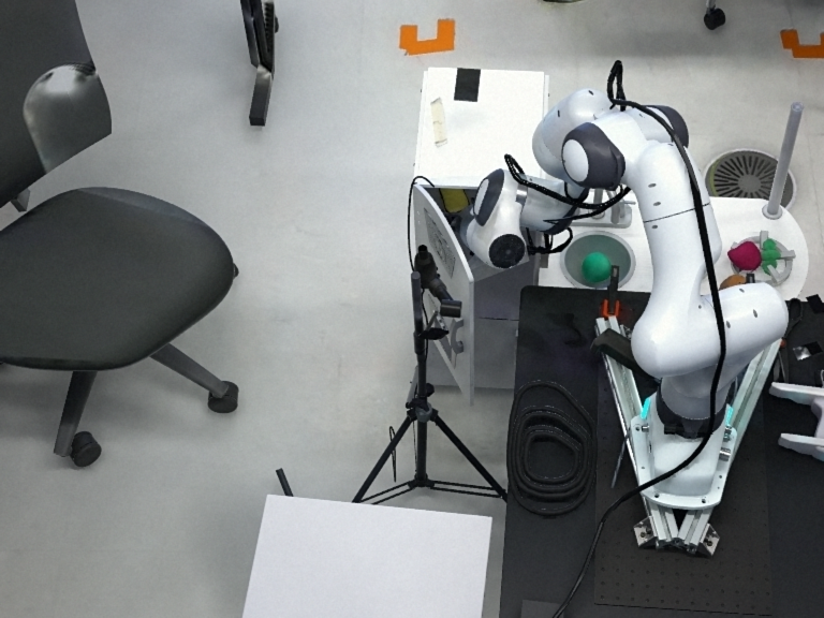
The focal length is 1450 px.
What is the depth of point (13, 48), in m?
2.97
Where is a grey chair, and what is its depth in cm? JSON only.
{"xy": [131, 263], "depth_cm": 316.6}
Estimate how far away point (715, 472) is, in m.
2.52
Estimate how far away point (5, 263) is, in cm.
318.0
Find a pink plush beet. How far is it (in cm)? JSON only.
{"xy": [754, 259], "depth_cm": 310.8}
